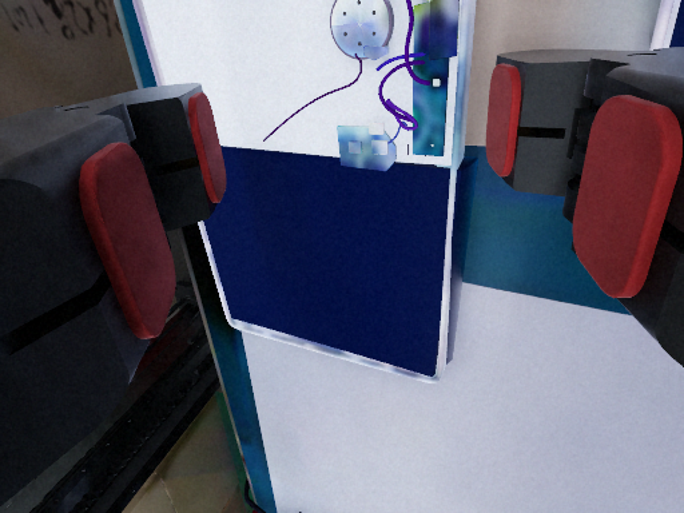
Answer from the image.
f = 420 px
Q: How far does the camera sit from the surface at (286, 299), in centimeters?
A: It's about 26.9 centimeters away.
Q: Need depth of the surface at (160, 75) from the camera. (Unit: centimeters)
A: Maybe 21.9 centimeters.
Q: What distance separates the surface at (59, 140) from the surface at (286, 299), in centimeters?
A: About 20.9 centimeters.
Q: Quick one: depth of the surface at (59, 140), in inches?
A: I'd say 2.6 inches.
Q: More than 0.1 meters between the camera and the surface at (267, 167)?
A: yes
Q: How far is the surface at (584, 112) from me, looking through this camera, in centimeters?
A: I'd say 11.0 centimeters.
